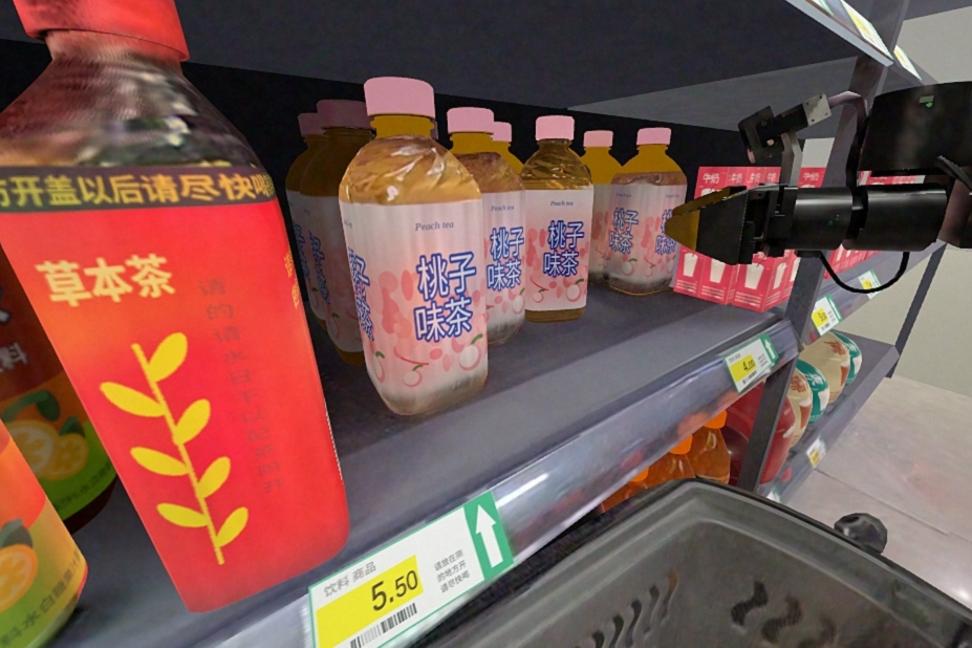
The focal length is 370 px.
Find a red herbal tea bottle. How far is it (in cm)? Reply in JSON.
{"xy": [148, 326], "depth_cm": 11.0}
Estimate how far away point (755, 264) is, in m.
0.457
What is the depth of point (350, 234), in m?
0.236
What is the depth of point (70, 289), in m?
0.100
